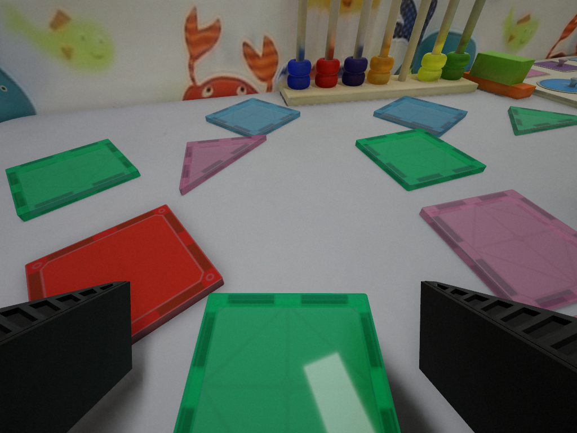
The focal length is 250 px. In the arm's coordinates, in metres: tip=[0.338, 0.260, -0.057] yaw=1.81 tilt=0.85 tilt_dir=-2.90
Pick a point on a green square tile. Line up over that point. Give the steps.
Green square tile: pixel (411, 154)
Spot straight below the gripper: (279, 330)
Offset right in the picture ≈ 0.109 m
Offset up in the picture ≈ 0.145 m
Picture right, in the arm's axes = (cos(yaw), sin(yaw)) = (cos(1.81), sin(1.81)) = (-0.237, 0.972)
Picture up, in the arm's axes = (-sin(yaw), cos(yaw)) = (-0.972, -0.237)
Move = offset right * picture right + offset up * picture up = 0.109 * (-0.237, 0.972) + 0.145 * (-0.972, -0.237) = (-0.167, 0.072) m
New position = tip + move = (0.338, 0.260) + (-0.167, 0.072) = (0.171, 0.332) m
Distance to move = sqrt((-0.167)^2 + 0.072^2) = 0.182 m
Already lined up (within 0.02 m)? 0.182 >= 0.02, so no
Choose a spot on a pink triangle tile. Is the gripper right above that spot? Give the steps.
Pink triangle tile: pixel (205, 164)
Spot straight below the gripper: (279, 330)
Offset right in the picture ≈ -0.062 m
Offset up in the picture ≈ 0.130 m
Picture right, in the arm's axes = (cos(yaw), sin(yaw)) = (cos(1.81), sin(1.81)) = (-0.237, 0.972)
Picture up, in the arm's axes = (-sin(yaw), cos(yaw)) = (-0.972, -0.237)
Move = offset right * picture right + offset up * picture up = -0.062 * (-0.237, 0.972) + 0.130 * (-0.972, -0.237) = (-0.112, -0.091) m
New position = tip + move = (0.338, 0.260) + (-0.112, -0.091) = (0.226, 0.169) m
Distance to move = sqrt((-0.112)^2 + (-0.091)^2) = 0.144 m
Lined up (within 0.02 m)? 0.144 >= 0.02, so no
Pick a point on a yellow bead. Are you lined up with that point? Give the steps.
Yellow bead: pixel (440, 59)
Spot straight below the gripper: (279, 330)
Offset right in the picture ≈ 0.200 m
Offset up in the picture ≈ 0.328 m
Picture right, in the arm's axes = (cos(yaw), sin(yaw)) = (cos(1.81), sin(1.81)) = (-0.237, 0.972)
Picture up, in the arm's axes = (-sin(yaw), cos(yaw)) = (-0.972, -0.237)
Move = offset right * picture right + offset up * picture up = 0.200 * (-0.237, 0.972) + 0.328 * (-0.972, -0.237) = (-0.366, 0.117) m
New position = tip + move = (0.338, 0.260) + (-0.366, 0.117) = (-0.028, 0.377) m
Distance to move = sqrt((-0.366)^2 + 0.117^2) = 0.384 m
Lined up (within 0.02 m)? 0.384 >= 0.02, so no
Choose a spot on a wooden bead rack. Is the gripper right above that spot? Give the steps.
Wooden bead rack: pixel (395, 87)
Spot straight below the gripper: (279, 330)
Offset right in the picture ≈ 0.144 m
Offset up in the picture ≈ 0.308 m
Picture right, in the arm's axes = (cos(yaw), sin(yaw)) = (cos(1.81), sin(1.81)) = (-0.237, 0.972)
Picture up, in the arm's axes = (-sin(yaw), cos(yaw)) = (-0.972, -0.237)
Move = offset right * picture right + offset up * picture up = 0.144 * (-0.237, 0.972) + 0.308 * (-0.972, -0.237) = (-0.334, 0.067) m
New position = tip + move = (0.338, 0.260) + (-0.334, 0.067) = (0.004, 0.327) m
Distance to move = sqrt((-0.334)^2 + 0.067^2) = 0.341 m
Lined up (within 0.02 m)? 0.341 >= 0.02, so no
